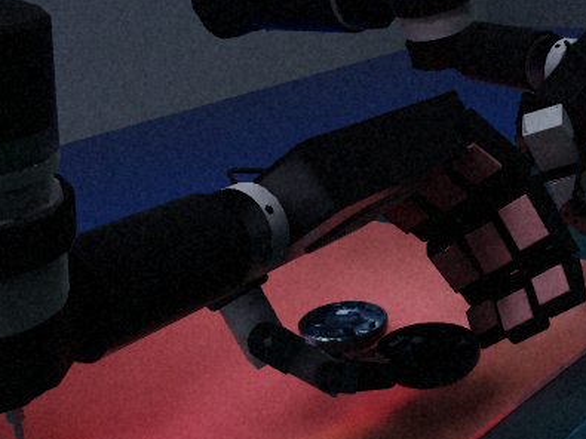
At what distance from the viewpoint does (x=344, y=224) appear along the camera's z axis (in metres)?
0.490

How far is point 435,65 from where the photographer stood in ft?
2.676

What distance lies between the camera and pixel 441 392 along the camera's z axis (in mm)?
620

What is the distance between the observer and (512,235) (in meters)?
0.568

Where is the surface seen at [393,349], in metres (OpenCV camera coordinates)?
(0.067, 0.086, 0.602)

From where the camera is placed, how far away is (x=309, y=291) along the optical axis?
0.821 meters

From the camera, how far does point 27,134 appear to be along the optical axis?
30.2 centimetres

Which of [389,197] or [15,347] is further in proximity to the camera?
[389,197]

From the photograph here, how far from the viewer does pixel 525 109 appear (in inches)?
26.40

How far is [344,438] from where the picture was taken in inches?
23.01

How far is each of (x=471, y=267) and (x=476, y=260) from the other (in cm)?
1.2

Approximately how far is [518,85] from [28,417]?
454 millimetres

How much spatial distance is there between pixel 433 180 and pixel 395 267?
0.918 feet

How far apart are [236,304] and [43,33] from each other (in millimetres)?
256

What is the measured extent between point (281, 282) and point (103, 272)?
487 mm

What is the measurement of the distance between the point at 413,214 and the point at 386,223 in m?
0.367

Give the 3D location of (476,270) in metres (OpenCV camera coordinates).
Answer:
(0.124, 0.034, 0.606)

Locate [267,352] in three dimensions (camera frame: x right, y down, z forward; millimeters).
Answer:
(-14, 76, 531)

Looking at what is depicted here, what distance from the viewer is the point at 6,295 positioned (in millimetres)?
313
